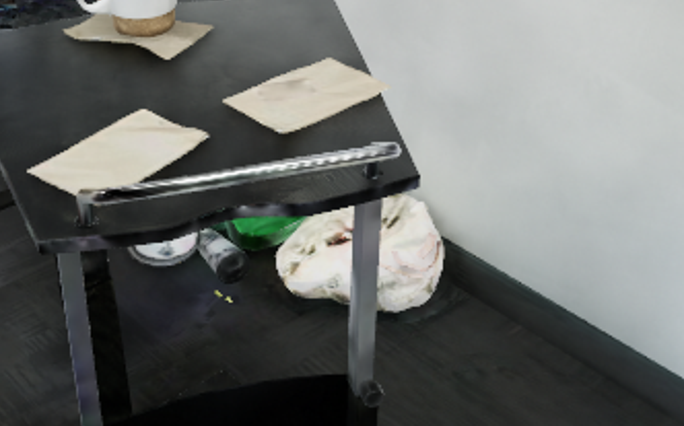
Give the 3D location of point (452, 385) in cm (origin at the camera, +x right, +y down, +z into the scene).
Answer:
(22.9, 36.3, 222.8)

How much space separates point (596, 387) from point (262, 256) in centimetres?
84.9

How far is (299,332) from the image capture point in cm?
236.3

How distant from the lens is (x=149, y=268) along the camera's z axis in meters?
2.552

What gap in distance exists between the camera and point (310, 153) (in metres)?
1.096

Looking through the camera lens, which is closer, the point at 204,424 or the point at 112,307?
the point at 204,424

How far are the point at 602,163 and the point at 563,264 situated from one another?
0.270 m

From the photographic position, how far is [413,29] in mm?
2291

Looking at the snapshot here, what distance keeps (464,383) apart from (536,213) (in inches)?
15.20

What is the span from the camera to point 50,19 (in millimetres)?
1546

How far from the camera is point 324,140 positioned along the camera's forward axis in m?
1.118

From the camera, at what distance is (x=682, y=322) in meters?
2.052

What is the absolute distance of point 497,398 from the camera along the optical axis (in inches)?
86.64

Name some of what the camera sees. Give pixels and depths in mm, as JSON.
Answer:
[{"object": "beige paper", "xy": [124, 145], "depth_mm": 1100}, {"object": "cylindrical container", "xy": [225, 262], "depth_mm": 2568}]

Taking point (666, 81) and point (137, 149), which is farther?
point (666, 81)

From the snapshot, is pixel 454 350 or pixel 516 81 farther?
pixel 454 350

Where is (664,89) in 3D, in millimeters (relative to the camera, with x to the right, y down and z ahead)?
(553, -212, 1886)

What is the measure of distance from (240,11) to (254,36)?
3.21 inches
